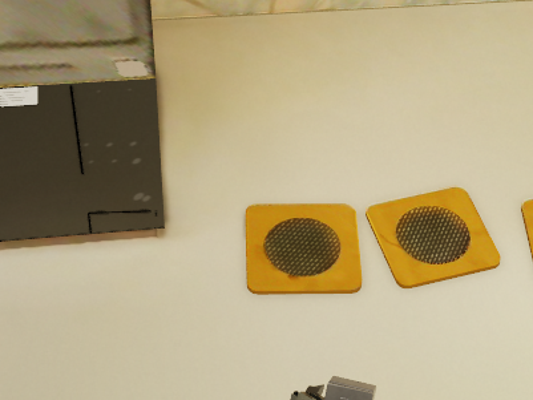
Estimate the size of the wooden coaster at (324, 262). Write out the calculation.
True size ≈ 14.8 cm
Edge pixels: (246, 249), (360, 249)
Size in the image = 360 - 246 = 114 px
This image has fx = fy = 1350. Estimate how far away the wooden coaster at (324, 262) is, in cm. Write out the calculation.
Distance from the camera = focal length * true size / size in the image = 1350 * 14.8 / 114 = 175.3 cm
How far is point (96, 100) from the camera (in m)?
1.536
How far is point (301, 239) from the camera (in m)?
1.767
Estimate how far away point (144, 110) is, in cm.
156.4
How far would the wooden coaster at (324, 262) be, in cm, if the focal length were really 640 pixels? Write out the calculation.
Distance from the camera = focal length * true size / size in the image = 640 * 14.8 / 114 = 83.1 cm
